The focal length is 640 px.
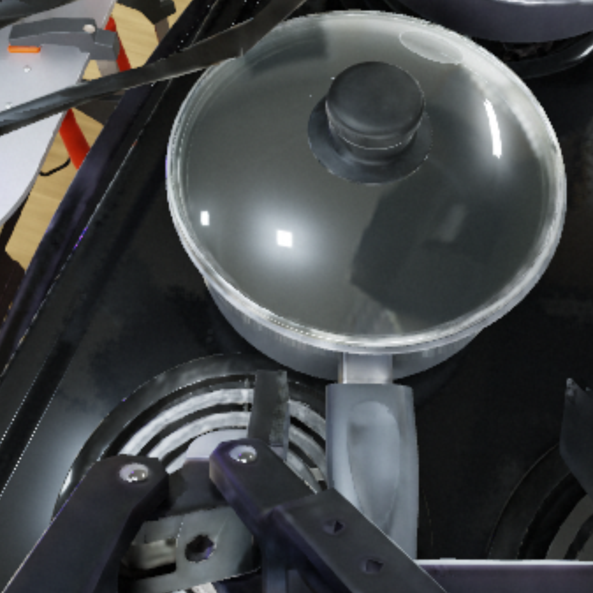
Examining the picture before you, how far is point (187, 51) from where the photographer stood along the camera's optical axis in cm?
10.3

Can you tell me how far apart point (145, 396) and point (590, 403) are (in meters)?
0.251

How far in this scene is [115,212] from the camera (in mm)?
385

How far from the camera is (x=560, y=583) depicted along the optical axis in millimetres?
93

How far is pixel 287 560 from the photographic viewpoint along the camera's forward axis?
92mm

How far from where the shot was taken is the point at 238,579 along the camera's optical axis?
12.0cm

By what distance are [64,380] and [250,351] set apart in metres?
0.102

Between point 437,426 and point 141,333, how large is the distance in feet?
0.560

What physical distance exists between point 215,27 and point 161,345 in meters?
0.233

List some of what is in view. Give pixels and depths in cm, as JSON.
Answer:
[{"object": "pot", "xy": [379, 424], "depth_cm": 26.6}, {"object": "pan", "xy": [548, 25], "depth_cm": 38.9}, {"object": "glass lid", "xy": [347, 132], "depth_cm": 26.1}]

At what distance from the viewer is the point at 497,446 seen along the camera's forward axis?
1.128 feet

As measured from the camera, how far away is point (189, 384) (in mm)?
350

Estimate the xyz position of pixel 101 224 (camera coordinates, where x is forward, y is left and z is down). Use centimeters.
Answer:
(38.2, 11.6, -4.4)

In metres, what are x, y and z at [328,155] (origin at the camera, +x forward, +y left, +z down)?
(0.280, -0.014, -0.063)

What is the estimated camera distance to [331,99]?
0.865ft
